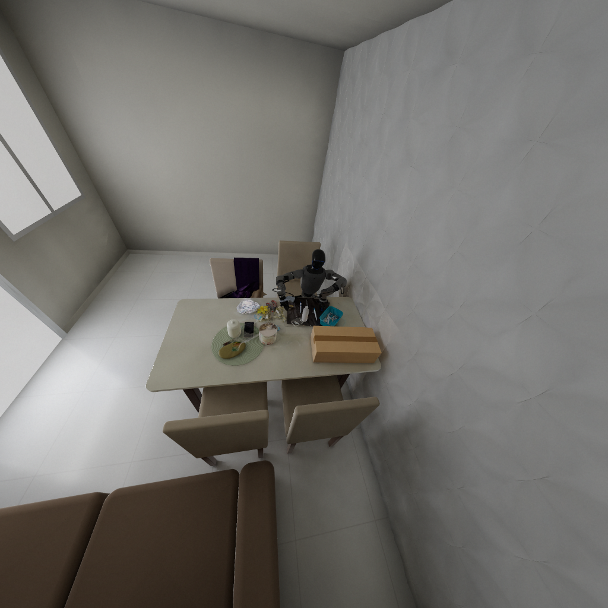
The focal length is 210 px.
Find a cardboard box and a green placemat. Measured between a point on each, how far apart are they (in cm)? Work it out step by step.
Cardboard box: pixel (361, 338), depth ~ 154.9 cm
Green placemat: pixel (218, 341), depth ~ 153.3 cm
Gap across the image ~ 107.3 cm
Depth gap = 154.9 - 153.3 = 1.6 cm
Total distance = sqrt(gap across the image**2 + depth gap**2) = sqrt(107.3**2 + 1.6**2) = 107.3 cm
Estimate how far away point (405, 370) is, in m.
1.328
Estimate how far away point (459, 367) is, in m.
0.968
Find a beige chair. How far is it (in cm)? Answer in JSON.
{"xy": [221, 276], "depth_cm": 198.7}
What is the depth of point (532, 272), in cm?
70.7
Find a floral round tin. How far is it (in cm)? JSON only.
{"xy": [267, 331], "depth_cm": 152.7}
